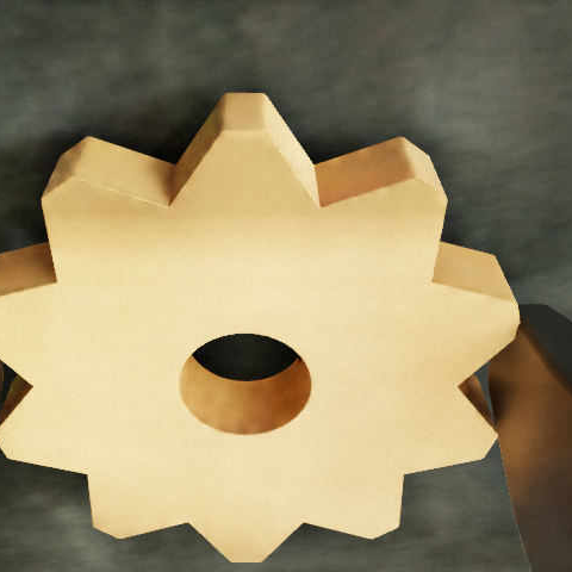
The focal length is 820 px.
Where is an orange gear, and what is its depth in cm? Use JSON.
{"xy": [254, 232], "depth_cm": 7.1}
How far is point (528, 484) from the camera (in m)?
0.074
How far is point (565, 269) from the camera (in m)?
0.092
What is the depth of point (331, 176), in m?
0.073
